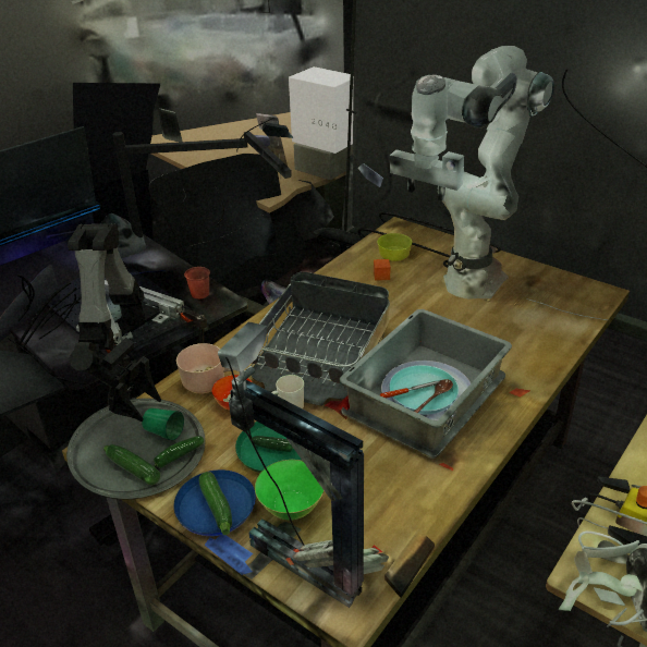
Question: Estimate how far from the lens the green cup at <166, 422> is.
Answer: 1.82m

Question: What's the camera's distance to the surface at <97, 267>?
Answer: 1.82m

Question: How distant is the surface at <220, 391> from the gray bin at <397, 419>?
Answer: 0.49m

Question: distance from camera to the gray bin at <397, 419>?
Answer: 1.81m

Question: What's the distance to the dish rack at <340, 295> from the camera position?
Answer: 2.15m

